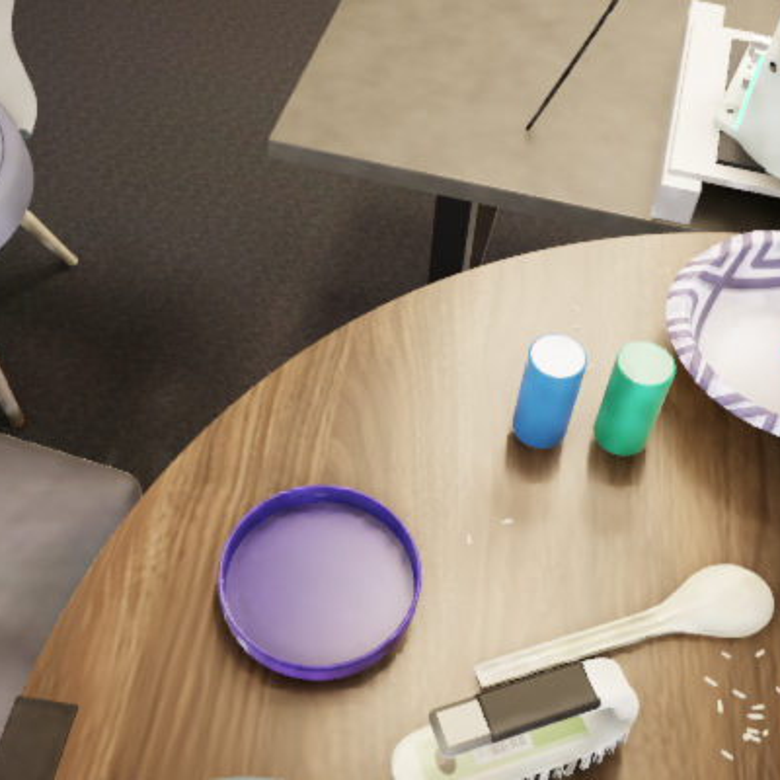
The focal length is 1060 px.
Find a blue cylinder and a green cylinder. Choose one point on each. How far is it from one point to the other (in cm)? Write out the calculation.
Blue cylinder: at (539, 394), depth ~ 52.2 cm
Green cylinder: at (628, 379), depth ~ 51.0 cm
Difference in the image plane ~ 4.2 cm
Depth difference = 52.2 - 51.0 = 1.2 cm
Total distance = sqrt(difference in the image plane**2 + depth difference**2) = sqrt(4.2**2 + 1.2**2) = 4.4 cm
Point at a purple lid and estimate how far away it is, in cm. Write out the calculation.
Location: (340, 580)
Opposite edges: (216, 582), (421, 582)
Apparent span = 421 - 216 = 205 px
True span ~ 9.6 cm
Depth = focal length * true span / apparent span = 1060 * 9.6 / 205 = 49.6 cm
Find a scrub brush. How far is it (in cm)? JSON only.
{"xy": [537, 722], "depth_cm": 40.0}
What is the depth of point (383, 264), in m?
2.124
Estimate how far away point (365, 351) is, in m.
0.591
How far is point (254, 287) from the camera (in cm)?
206.8
